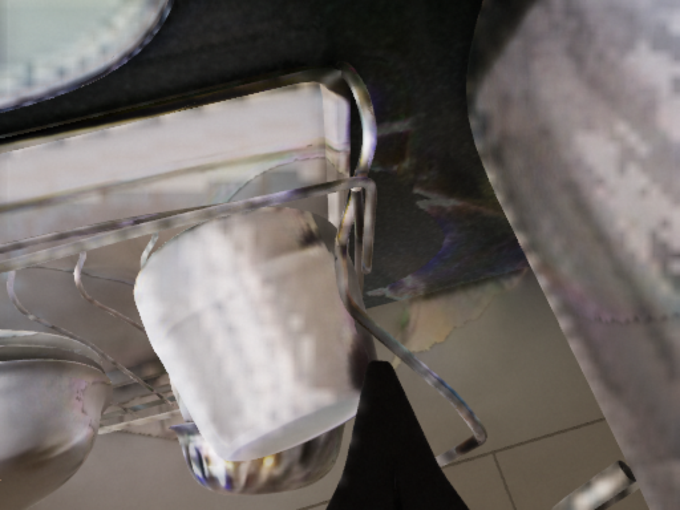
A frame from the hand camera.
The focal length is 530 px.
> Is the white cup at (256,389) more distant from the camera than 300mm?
no
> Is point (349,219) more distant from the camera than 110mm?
yes
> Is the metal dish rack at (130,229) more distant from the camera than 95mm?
yes
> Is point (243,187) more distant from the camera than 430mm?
no
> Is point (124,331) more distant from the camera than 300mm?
yes
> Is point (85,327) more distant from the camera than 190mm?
yes
